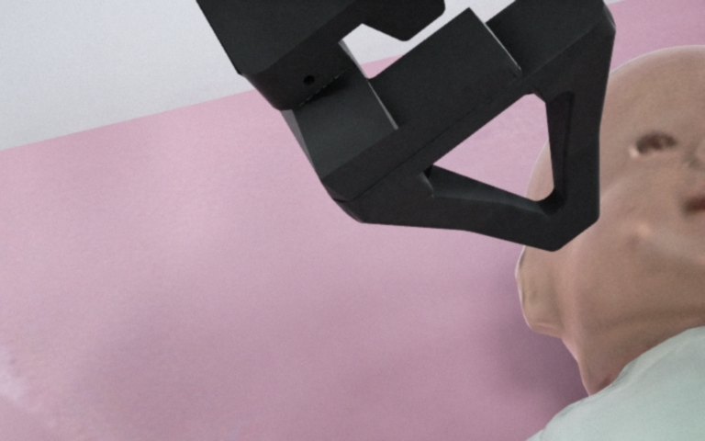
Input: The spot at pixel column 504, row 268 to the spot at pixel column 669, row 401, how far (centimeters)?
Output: 19.7
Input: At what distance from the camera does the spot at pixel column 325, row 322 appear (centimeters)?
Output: 73.9
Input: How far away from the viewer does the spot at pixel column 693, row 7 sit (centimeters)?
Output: 91.8
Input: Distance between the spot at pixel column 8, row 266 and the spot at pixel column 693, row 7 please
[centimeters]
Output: 35.9
